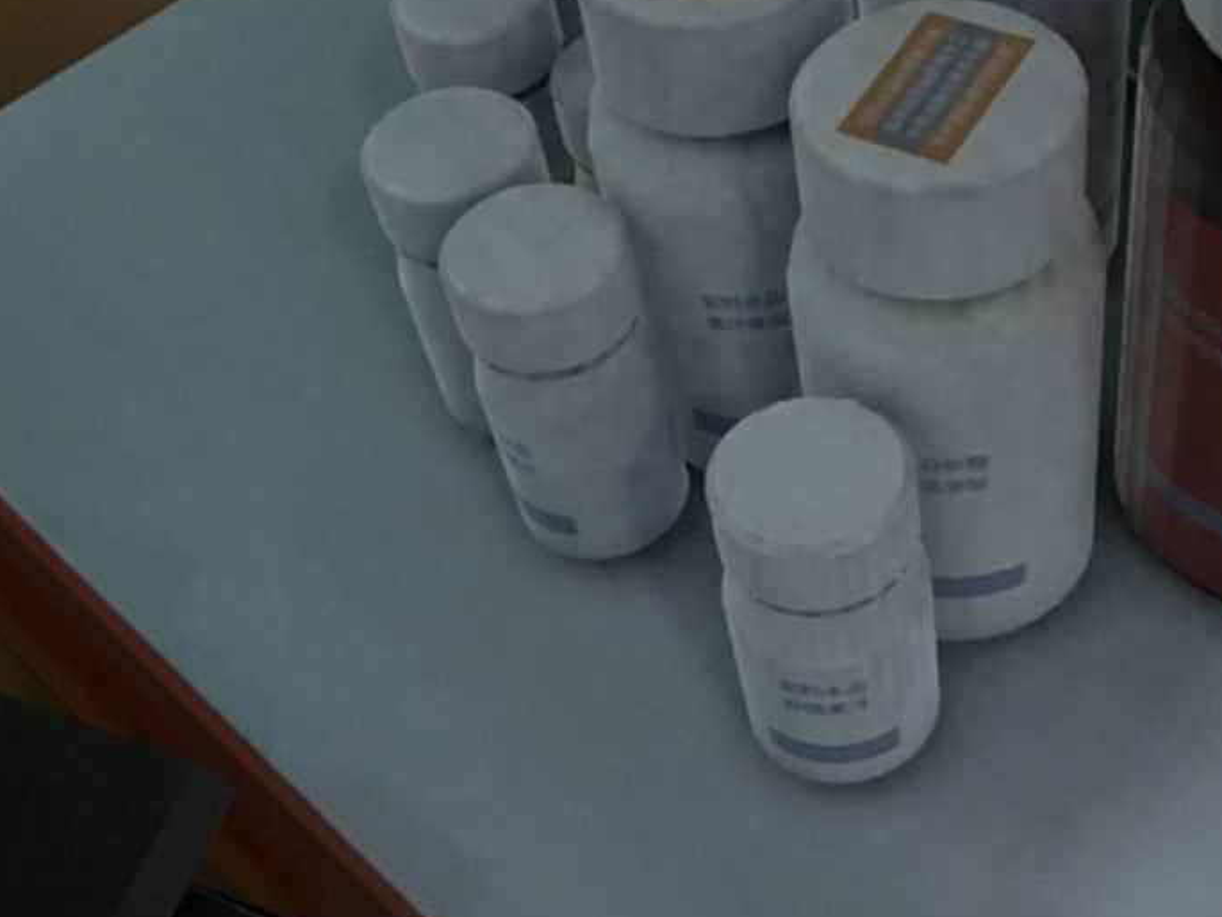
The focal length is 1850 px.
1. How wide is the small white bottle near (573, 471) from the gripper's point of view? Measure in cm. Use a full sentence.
Width-wise, the small white bottle near (573, 471) comes in at 2.9 centimeters.
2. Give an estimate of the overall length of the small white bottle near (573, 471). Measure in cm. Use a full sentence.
The estimated length of the small white bottle near (573, 471) is 6.4 centimeters.
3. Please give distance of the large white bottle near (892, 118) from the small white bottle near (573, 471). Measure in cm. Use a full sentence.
The straight-line distance between the large white bottle near (892, 118) and the small white bottle near (573, 471) is 8.9 centimeters.
